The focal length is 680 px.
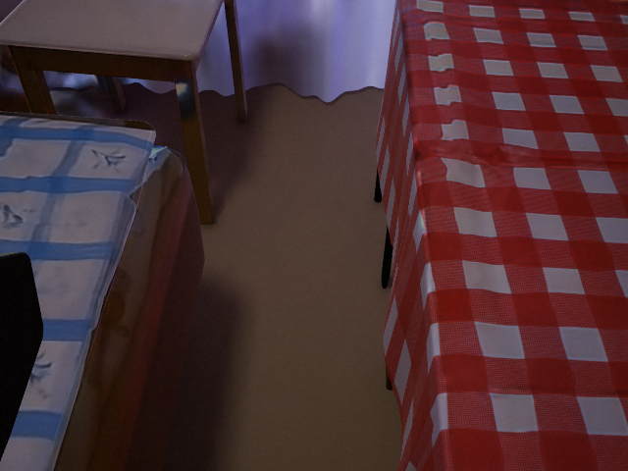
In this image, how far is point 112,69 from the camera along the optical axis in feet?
4.19

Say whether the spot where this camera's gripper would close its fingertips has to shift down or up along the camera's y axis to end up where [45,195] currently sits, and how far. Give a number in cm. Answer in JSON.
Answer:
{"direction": "up", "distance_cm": 5.9}

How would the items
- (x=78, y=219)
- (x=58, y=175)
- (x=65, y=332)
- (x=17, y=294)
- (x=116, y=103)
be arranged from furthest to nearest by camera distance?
1. (x=116, y=103)
2. (x=58, y=175)
3. (x=78, y=219)
4. (x=65, y=332)
5. (x=17, y=294)

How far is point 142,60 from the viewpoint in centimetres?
125.2

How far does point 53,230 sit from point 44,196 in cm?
6.5

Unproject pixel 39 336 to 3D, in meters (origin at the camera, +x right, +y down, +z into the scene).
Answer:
(-0.041, 0.015, 0.103)

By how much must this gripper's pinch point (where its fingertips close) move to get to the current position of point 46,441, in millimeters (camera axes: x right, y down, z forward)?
(-258, 189, 547)

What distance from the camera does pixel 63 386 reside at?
69.0 cm

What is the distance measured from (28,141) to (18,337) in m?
0.94

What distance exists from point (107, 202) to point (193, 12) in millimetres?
578

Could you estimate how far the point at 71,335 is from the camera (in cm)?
73.3

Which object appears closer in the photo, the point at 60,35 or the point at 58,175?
the point at 58,175

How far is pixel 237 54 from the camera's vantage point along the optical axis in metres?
1.62

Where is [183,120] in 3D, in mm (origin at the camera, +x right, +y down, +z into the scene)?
(-256, -226, 1331)

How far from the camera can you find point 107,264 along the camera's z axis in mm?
801

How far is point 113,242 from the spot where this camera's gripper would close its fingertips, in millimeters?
764

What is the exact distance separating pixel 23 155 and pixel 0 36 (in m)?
0.43

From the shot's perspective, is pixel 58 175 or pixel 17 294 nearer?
pixel 17 294

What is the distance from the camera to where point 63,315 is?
0.75 metres

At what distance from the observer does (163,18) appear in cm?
128.7

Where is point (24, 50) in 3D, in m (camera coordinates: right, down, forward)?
(-0.543, -0.346, 1.275)

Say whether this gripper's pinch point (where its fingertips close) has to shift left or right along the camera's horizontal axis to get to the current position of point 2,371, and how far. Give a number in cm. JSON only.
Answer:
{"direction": "left", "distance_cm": 4.5}

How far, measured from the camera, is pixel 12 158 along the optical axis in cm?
93.1

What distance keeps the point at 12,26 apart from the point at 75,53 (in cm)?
12.9

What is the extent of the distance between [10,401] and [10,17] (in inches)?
54.31

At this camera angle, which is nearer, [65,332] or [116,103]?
[65,332]

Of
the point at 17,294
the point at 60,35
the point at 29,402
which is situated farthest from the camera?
the point at 60,35
